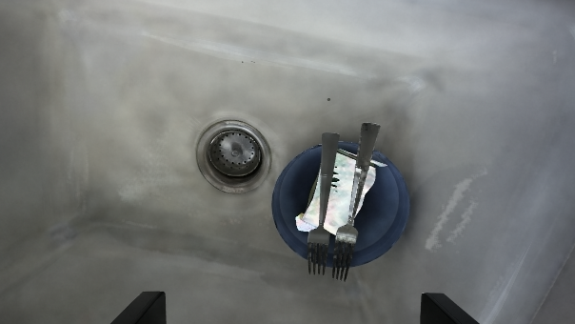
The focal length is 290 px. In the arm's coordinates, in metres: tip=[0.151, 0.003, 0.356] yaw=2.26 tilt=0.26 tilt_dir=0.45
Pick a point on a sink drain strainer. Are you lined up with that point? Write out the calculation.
Sink drain strainer: pixel (224, 152)
Spot straight below the gripper: (297, 140)
Error right in the image ≈ -0.118 m
Error up in the image ≈ -0.030 m
Image right, in the arm's axes = (cos(yaw), sin(yaw)) = (cos(2.26), sin(2.26)) = (-0.636, 0.772)
Image up, in the arm's axes = (-sin(yaw), cos(yaw)) = (-0.772, -0.636)
Move = error right · image right + error up · image up = -0.118 · (-0.636, 0.772) + (-0.030) · (-0.772, -0.636) = (0.098, -0.072) m
New position = tip + move = (0.151, 0.003) + (0.098, -0.072) = (0.249, -0.069) m
Length of the move = √(0.098² + (-0.072)²) = 0.122 m
Lined up (within 0.02 m)? 0.122 ≥ 0.02, so no
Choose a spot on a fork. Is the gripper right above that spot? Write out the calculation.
Fork: pixel (347, 234)
Spot straight below the gripper: (297, 140)
Error right in the image ≈ 0.069 m
Error up in the image ≈ -0.111 m
Image right, in the arm's axes = (cos(yaw), sin(yaw)) = (cos(2.26), sin(2.26)) = (-0.636, 0.772)
Image up, in the arm's axes = (-sin(yaw), cos(yaw)) = (-0.772, -0.636)
Move = error right · image right + error up · image up = 0.069 · (-0.636, 0.772) + (-0.111) · (-0.772, -0.636) = (0.042, 0.124) m
New position = tip + move = (0.151, 0.003) + (0.042, 0.124) = (0.193, 0.127) m
Length of the move = √(0.042² + 0.124²) = 0.131 m
Lined up (within 0.02 m)? 0.131 ≥ 0.02, so no
